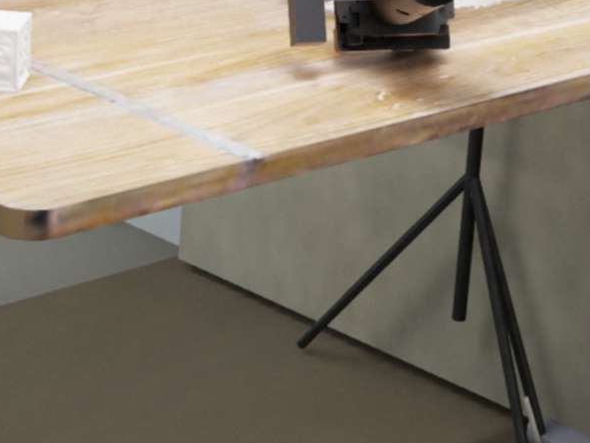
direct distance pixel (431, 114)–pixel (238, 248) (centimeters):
188
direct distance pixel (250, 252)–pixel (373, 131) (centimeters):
190
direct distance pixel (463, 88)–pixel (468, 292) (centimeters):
142
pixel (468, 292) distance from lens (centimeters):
339
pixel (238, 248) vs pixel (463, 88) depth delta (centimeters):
180
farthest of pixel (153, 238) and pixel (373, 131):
pixel (153, 238)
